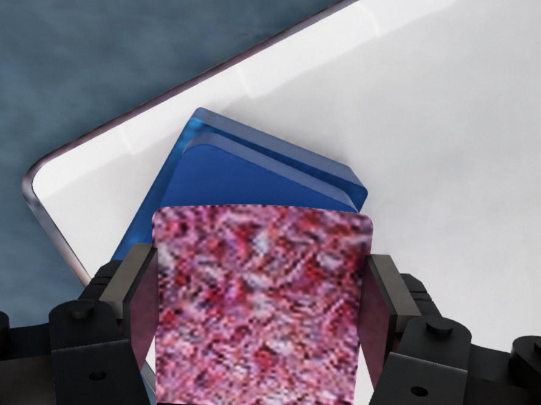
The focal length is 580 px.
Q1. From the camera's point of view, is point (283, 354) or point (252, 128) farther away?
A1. point (252, 128)

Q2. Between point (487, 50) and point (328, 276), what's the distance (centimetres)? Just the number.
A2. 12.8

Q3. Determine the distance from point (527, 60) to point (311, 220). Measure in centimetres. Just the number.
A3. 13.4

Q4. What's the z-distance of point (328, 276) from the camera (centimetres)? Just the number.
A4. 15.4

